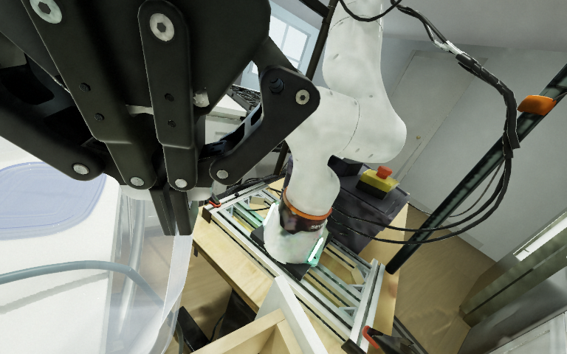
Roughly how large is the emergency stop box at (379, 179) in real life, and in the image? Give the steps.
Physical size: about 9.6 cm
Edges: (371, 195), (386, 166)
Size in pixels = sqrt((386 - 371)^2 + (195 - 166)^2) = 33 px
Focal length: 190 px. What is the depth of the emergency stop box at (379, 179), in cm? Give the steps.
Distance = focal length * physical size / size in pixels = 190 * 9.6 / 33 = 55.3 cm
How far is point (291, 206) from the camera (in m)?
0.423
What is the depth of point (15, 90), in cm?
7.5
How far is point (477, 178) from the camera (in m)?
0.449
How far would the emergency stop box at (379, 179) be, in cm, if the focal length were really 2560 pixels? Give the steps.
Distance = focal length * physical size / size in pixels = 2560 * 9.6 / 33 = 744.7 cm
